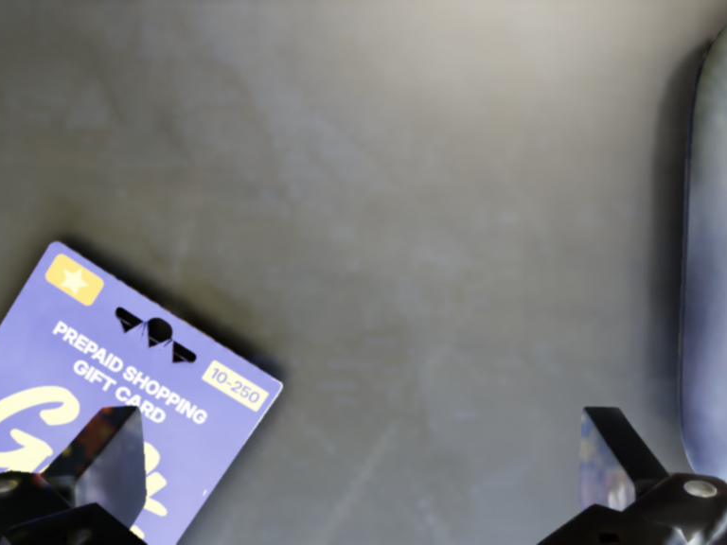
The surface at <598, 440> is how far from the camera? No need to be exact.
15 centimetres.
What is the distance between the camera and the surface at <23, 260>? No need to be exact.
29 centimetres.
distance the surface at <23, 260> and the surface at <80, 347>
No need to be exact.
4 centimetres.
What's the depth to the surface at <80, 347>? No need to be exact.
29 centimetres.
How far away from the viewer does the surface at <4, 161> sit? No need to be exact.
28 centimetres.
